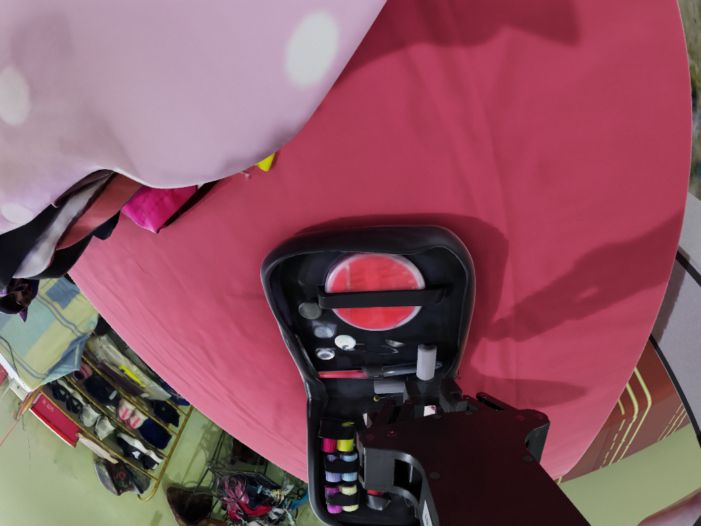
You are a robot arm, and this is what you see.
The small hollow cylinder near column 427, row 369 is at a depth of 0.194 metres.
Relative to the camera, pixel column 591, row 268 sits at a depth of 0.156 metres.
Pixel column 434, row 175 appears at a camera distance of 0.139 metres.
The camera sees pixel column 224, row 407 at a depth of 0.313 metres.
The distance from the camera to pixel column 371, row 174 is 0.143 metres.
